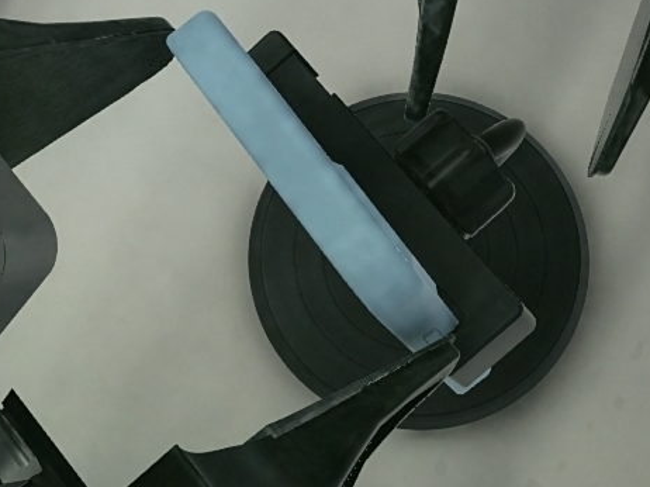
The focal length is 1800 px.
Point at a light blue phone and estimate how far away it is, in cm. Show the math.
Location: (358, 218)
Opposite edges: (285, 202), (335, 163)
Apparent size = √((335 − 285)² + (202 − 163)²) = 63 px
Physical size ≈ 1.2 cm
Depth = focal length × physical size ÷ apparent size = 1800 × 1.2 ÷ 63 = 34.3 cm
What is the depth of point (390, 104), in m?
0.61
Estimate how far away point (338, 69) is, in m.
0.63
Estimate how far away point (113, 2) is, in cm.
63.7
